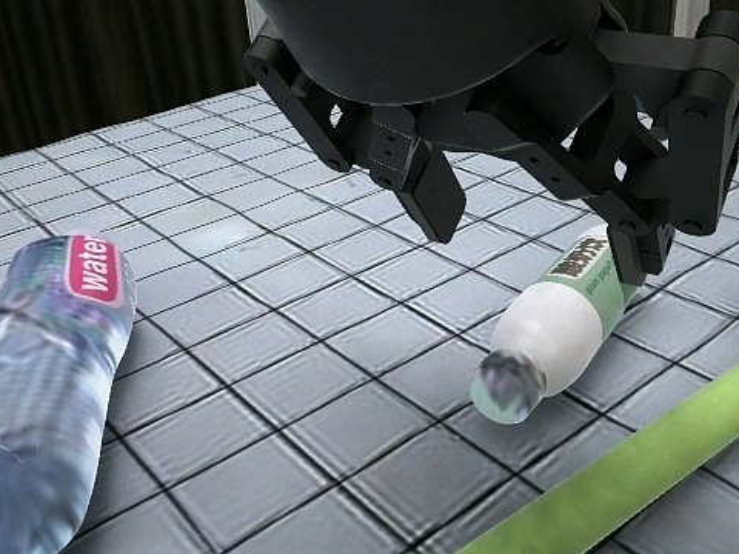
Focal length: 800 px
Q: I want the one farther from the camera, pixel <518, 85> or the plastic water bottle at <23, 420>.
A: the plastic water bottle at <23, 420>
Q: What's the spatial distance between pixel <641, 63> and the plastic water bottle at <23, 420>, in inches?
A: 7.9 in
Q: Work out how far pixel <673, 200> is from the camera's viewpoint. [inches]
A: 8.2 in
Q: Please report the distance between the lens and pixel <336, 74>. [inches]
A: 6.8 in
